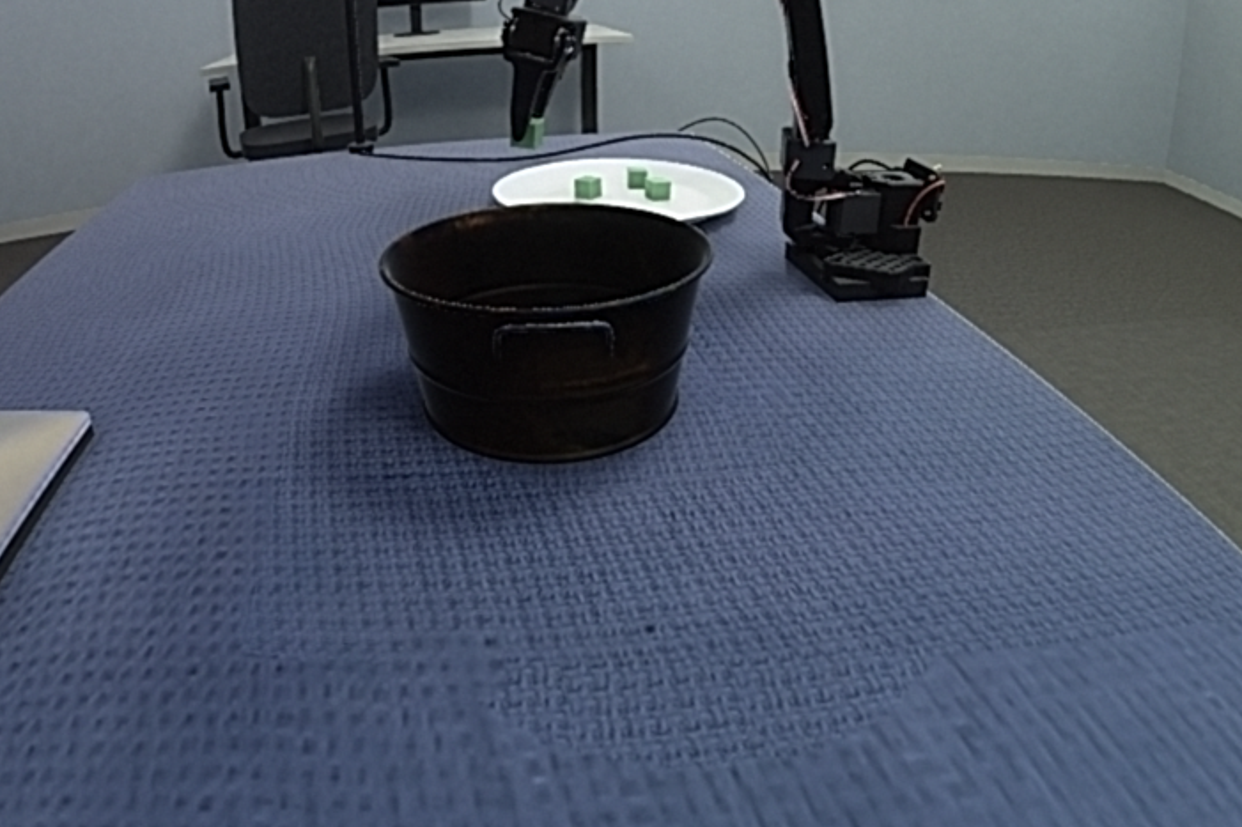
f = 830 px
Operator: What's the actual width of the dark container near (521, 323)?
Robot: Something like 14.0 cm.
Operator: Depth of the dark container near (521, 323) from the viewer?
Robot: It's roughly 35.9 cm from the lens.
